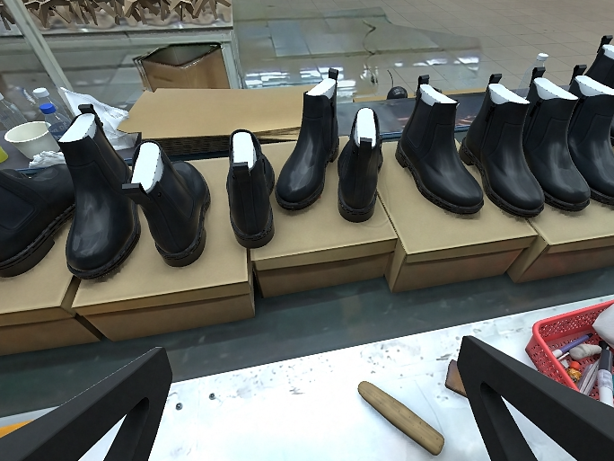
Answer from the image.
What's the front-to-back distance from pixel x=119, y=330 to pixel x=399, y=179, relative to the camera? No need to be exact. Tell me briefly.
Something like 4 in.
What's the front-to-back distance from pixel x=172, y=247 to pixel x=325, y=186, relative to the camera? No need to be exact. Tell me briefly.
Something like 6 in.
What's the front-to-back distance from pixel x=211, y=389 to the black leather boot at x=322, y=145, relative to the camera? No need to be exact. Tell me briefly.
Something like 5 in.
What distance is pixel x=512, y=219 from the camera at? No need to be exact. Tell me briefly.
I'd estimate 22 in.
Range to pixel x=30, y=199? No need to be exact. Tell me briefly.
That's 21 in.
